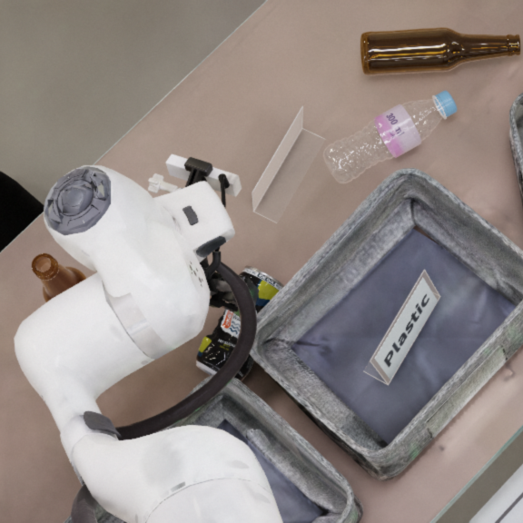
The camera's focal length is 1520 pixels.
Q1. Along its longest axis, how long is the clear plastic bottle at (397, 133)?
[A] 0.24 meters
[B] 0.15 meters
A1. [B]

Q2. Along its longest axis, how long is the brown glass bottle at (429, 45)?
[A] 0.19 meters
[B] 0.30 meters
A2. [A]

Q3. How much is the width of the clear plastic bottle at (397, 133)?
[A] 0.10 meters
[B] 0.17 meters
[C] 0.05 meters
A3. [C]

Q4. What would you say the width of the brown glass bottle at (429, 45) is?
[A] 0.03 meters
[B] 0.02 meters
[C] 0.08 meters
[D] 0.05 meters
A4. [D]

Q5. What's the 3D distance the clear plastic bottle at (397, 133) to the brown glass bottle at (429, 45)?
[A] 0.06 meters
[B] 0.03 meters
[C] 0.23 meters
[D] 0.12 meters
A5. [D]

Q6. From the camera, how far is the grey fabric basket at (320, 349)?
[A] 1.77 meters
[B] 1.04 meters
A6. [A]

